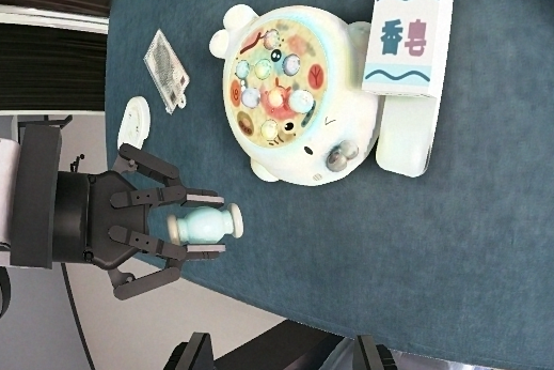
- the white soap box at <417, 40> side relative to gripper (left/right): right
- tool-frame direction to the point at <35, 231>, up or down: up
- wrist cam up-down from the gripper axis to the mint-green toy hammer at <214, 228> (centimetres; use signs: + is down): -1.0
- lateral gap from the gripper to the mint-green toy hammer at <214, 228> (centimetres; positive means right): -6.8
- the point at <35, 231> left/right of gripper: left
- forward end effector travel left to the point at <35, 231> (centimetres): 2.6
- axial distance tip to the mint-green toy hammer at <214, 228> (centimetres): 16.0
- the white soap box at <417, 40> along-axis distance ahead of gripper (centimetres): 13.6
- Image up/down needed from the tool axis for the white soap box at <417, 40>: up
